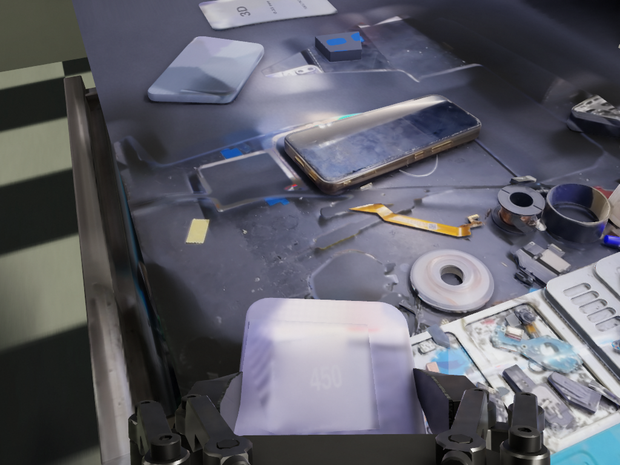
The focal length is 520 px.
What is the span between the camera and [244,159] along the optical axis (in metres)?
0.444

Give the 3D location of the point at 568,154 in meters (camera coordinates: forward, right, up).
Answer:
(0.442, 0.218, 0.066)

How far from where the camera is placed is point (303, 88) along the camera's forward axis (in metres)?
0.526

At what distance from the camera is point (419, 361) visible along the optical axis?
296 mm

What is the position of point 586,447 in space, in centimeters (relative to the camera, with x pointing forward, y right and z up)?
(25.4, 13.4, -10.4)

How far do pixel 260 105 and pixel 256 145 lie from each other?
0.067 m

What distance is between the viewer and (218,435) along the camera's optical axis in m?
0.122

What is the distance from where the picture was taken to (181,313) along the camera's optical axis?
330 mm

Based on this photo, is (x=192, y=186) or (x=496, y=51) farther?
(x=496, y=51)

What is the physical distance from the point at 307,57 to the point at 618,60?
1.089 feet

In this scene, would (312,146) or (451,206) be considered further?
(312,146)

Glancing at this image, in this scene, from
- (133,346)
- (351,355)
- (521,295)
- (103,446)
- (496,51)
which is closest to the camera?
(351,355)

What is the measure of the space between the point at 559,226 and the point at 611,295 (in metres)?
0.065

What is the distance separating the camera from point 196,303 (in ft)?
1.101

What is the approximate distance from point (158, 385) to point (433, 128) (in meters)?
0.303

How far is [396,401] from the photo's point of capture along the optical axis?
0.213 m

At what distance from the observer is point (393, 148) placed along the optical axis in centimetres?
43.0
